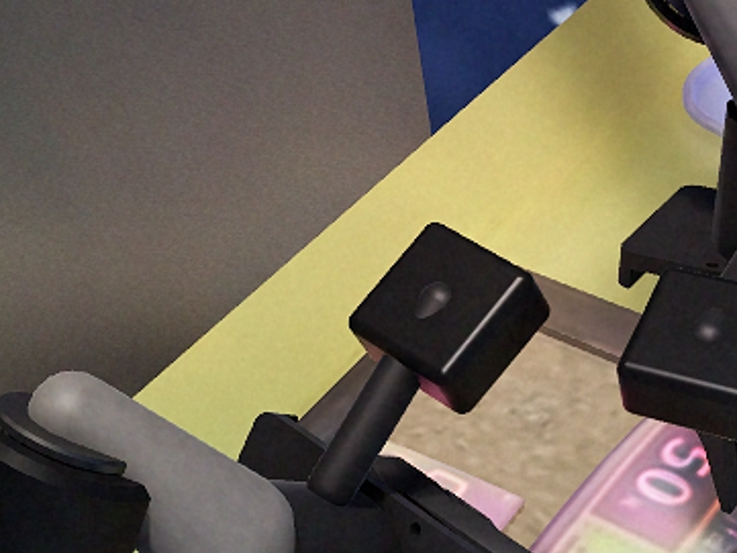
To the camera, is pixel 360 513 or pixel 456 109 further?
pixel 456 109

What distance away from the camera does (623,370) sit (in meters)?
0.544

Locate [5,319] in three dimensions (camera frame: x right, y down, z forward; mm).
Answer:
(-377, 44, 1991)

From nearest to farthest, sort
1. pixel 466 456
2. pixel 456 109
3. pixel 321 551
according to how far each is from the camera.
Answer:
pixel 321 551, pixel 466 456, pixel 456 109

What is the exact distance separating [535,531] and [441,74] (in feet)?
2.043

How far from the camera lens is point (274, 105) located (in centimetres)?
220.4

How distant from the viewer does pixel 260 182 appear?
2.101m

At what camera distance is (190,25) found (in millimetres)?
2350

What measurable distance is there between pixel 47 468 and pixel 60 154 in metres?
1.740

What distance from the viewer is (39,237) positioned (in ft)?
6.837

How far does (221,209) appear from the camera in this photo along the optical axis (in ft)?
6.813

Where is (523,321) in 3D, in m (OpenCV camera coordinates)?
(0.044, 0.013, 0.546)

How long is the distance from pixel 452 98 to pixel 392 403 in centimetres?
77.2

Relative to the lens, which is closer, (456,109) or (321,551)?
(321,551)

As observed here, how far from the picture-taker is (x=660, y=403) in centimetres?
54.6

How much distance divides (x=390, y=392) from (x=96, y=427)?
90mm

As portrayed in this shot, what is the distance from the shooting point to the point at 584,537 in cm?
70.4

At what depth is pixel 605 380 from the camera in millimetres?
765

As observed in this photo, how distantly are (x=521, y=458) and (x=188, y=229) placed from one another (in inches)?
53.04

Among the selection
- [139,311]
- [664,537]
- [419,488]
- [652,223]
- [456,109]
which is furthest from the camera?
[139,311]

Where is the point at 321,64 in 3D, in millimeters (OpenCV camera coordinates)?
(-55, -247, 2251)

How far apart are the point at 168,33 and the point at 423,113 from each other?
0.377 meters

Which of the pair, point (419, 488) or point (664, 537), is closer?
point (419, 488)
